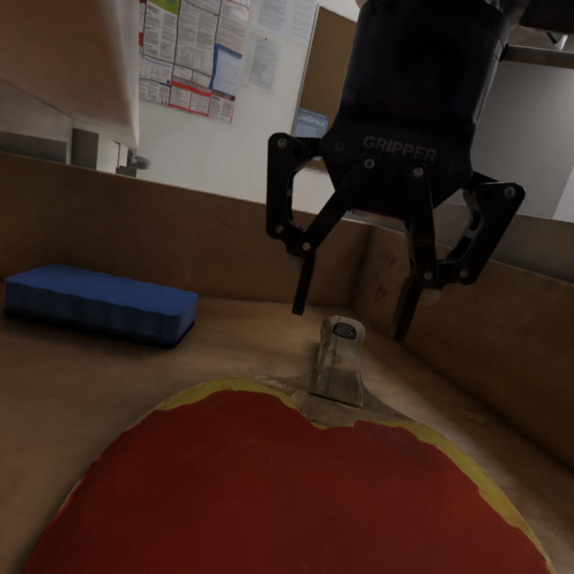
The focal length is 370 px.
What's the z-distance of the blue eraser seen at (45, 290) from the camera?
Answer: The camera's distance to the blue eraser seen at (45, 290) comes out to 0.22 meters.
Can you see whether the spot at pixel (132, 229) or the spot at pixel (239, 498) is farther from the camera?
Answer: Comparing the spot at pixel (132, 229) with the spot at pixel (239, 498), the object at greater depth is the spot at pixel (132, 229).
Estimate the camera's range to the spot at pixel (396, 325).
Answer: The spot at pixel (396, 325) has a depth from the camera of 0.23 meters.
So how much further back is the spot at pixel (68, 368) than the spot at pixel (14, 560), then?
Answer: The camera's distance to the spot at pixel (68, 368) is greater than its distance to the spot at pixel (14, 560) by 0.09 meters.
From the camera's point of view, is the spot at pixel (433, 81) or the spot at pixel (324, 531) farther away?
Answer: Measured from the camera, the farther of the spot at pixel (324, 531) and the spot at pixel (433, 81) is the spot at pixel (433, 81).
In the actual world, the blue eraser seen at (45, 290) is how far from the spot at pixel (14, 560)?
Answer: The Euclidean distance from the blue eraser seen at (45, 290) to the spot at pixel (14, 560) measures 0.15 meters.
